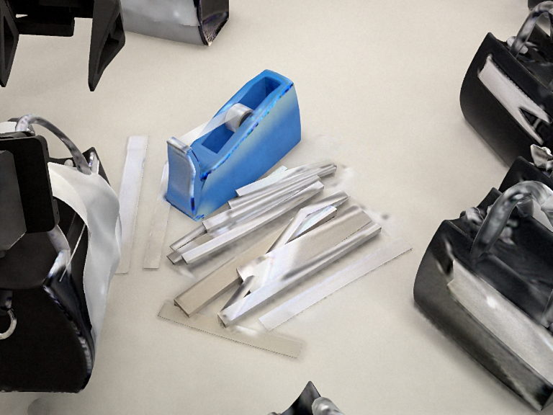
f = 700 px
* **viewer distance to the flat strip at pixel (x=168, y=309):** 82.6 centimetres
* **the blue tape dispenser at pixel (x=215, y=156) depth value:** 91.6 centimetres
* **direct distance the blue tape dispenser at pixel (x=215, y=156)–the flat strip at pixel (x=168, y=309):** 21.2 centimetres
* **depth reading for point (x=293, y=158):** 100.1 centimetres
